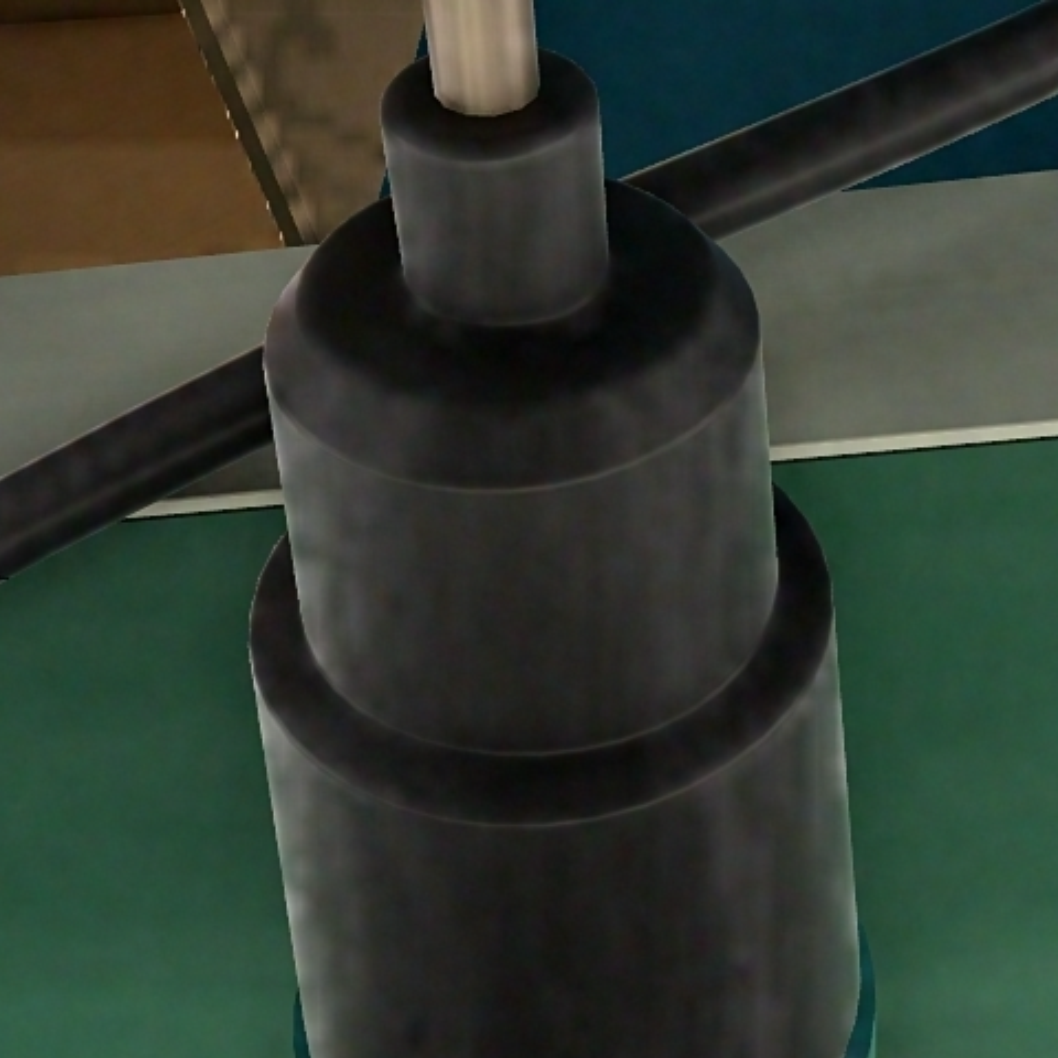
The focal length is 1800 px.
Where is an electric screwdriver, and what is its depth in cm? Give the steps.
Pixel: (499, 1021)
Edge pixels: (254, 676), (835, 613)
Size in pixels = sqrt((835 - 254)^2 + (676 - 613)^2) = 584 px
True size ≈ 2.8 cm
Depth = focal length * true size / size in pixels = 1800 * 2.8 / 584 = 8.6 cm
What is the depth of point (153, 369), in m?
0.12
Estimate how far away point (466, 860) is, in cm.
8.0
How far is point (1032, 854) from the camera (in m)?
0.14
